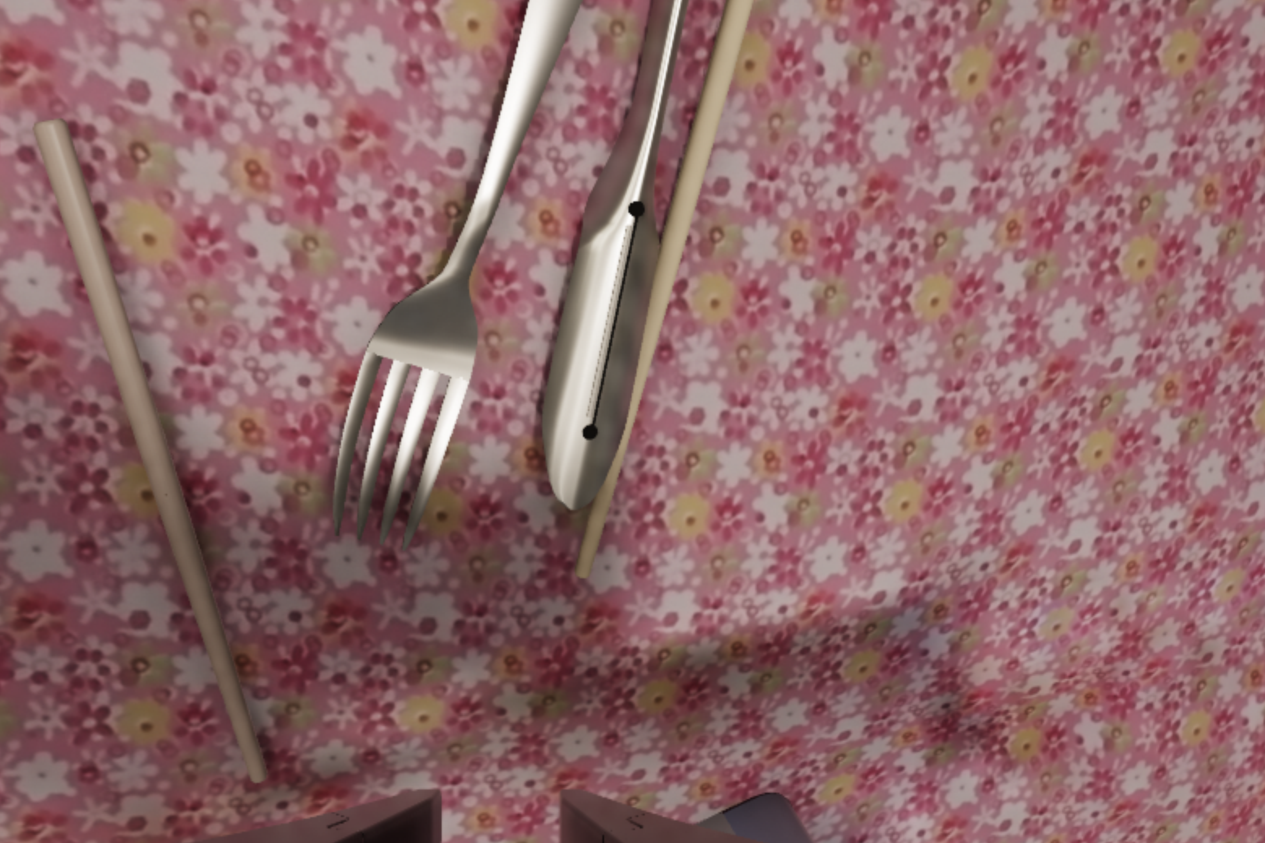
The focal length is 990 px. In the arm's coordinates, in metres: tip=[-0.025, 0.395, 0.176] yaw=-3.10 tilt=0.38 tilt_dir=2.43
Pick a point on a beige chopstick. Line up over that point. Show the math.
Beige chopstick: pixel (192, 561)
Spot straight below the gripper: (419, 572)
Error right in the image: about -0.055 m
Error up in the image: about 0.014 m
Image right, in the arm's axes = (cos(yaw), sin(yaw)) = (cos(-3.10), sin(-3.10)) = (-0.999, -0.042)
Image up, in the arm's axes = (-sin(yaw), cos(yaw)) = (0.042, -0.999)
Move = error right * image right + error up * image up = -0.055 * (-0.999, -0.042) + 0.014 * (0.042, -0.999) = (0.056, -0.012) m
Goal = tip + move = (-0.025, 0.395) + (0.056, -0.012) = (0.031, 0.383) m
Length of the move = sqrt(0.056^2 + (-0.012)^2) = 0.057 m
Lined up before moving (within 0.02 m)? 0.057 >= 0.02, so no
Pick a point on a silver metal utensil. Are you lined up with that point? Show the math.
Silver metal utensil: pixel (616, 228)
Spot straight below the gripper: (419, 572)
Error right in the image: about 0.050 m
Error up in the image: about 0.091 m
Image right, in the arm's axes = (cos(yaw), sin(yaw)) = (cos(-3.10), sin(-3.10)) = (-0.999, -0.042)
Image up, in the arm's axes = (-sin(yaw), cos(yaw)) = (0.042, -0.999)
Move = error right * image right + error up * image up = 0.050 * (-0.999, -0.042) + 0.091 * (0.042, -0.999) = (-0.046, -0.093) m
Goal = tip + move = (-0.025, 0.395) + (-0.046, -0.093) = (-0.071, 0.302) m
Length of the move = sqrt((-0.046)^2 + (-0.093)^2) = 0.104 m
Lined up (within 0.02 m)? 0.104 >= 0.02, so no
